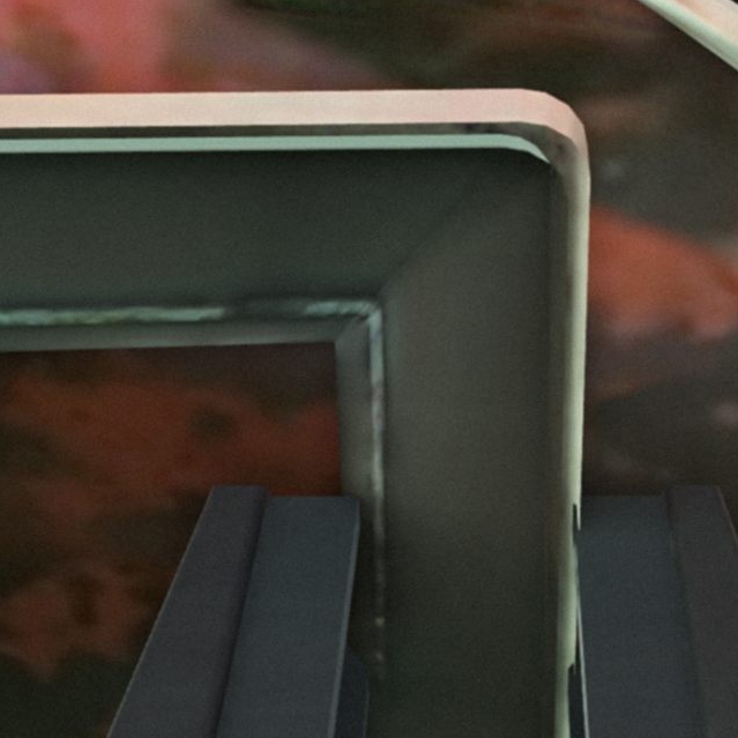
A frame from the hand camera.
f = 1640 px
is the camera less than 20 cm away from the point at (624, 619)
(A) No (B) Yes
B
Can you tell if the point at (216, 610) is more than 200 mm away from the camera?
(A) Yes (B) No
B
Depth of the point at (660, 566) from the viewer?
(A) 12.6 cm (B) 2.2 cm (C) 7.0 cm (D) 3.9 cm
A
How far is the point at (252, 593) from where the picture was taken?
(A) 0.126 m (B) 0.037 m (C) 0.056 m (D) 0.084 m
A
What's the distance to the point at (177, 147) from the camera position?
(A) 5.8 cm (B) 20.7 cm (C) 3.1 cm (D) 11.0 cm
D
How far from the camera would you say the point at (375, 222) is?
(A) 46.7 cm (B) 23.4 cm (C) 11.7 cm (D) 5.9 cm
C
